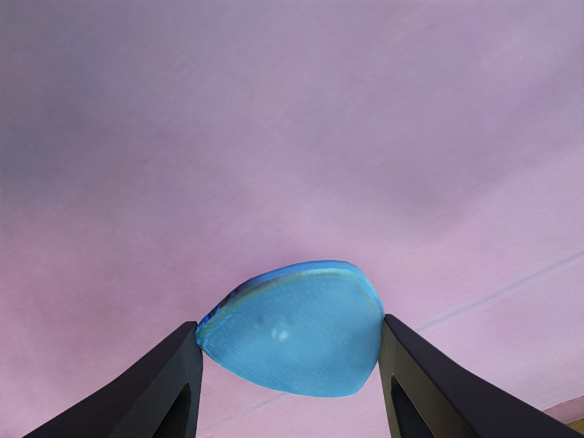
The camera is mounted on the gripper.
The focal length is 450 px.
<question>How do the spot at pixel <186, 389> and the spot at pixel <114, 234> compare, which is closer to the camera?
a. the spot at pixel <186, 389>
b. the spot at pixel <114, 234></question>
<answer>a.</answer>
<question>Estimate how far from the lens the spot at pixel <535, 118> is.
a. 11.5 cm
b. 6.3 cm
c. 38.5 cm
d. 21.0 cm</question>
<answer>a.</answer>
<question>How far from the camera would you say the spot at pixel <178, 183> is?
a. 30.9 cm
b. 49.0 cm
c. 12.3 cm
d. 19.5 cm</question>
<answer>c.</answer>
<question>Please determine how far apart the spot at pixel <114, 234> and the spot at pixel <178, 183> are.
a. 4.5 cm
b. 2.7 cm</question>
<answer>b.</answer>
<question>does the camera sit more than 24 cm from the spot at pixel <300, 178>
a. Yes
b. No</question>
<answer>b.</answer>
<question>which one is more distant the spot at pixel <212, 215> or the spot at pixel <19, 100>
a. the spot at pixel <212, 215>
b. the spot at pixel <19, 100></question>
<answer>a.</answer>
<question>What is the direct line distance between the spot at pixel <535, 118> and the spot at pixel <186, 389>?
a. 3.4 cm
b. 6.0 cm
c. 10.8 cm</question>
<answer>c.</answer>
